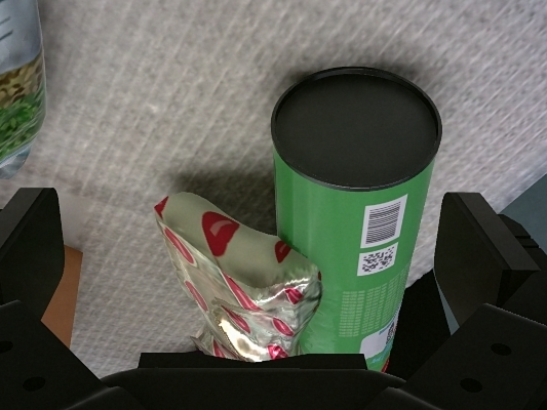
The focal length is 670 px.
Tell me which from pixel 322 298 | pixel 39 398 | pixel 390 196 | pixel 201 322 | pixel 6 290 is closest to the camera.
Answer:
pixel 39 398

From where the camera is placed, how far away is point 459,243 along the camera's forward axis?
0.138 metres

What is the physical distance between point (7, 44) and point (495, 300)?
0.180 meters

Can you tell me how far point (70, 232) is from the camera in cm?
37.0

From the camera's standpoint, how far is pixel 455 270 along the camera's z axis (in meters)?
0.140

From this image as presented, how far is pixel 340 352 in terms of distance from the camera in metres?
0.362

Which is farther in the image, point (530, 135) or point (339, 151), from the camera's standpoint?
point (530, 135)

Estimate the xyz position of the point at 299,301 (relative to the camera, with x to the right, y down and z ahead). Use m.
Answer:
(0.012, 0.044, 0.306)

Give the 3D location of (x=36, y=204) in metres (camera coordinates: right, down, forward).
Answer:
(-0.048, 0.000, 0.134)

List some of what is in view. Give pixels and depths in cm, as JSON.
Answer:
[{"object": "green can", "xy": [381, 158], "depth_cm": 26.3}]

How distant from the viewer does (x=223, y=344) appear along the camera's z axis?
13.93 inches

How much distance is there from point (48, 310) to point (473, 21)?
24.9cm

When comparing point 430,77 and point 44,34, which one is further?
point 430,77

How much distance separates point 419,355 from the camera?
2.371 feet

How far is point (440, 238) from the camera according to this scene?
0.495ft

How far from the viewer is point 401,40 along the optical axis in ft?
0.935

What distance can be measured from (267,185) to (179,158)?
0.165ft

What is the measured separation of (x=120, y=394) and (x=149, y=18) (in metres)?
0.218
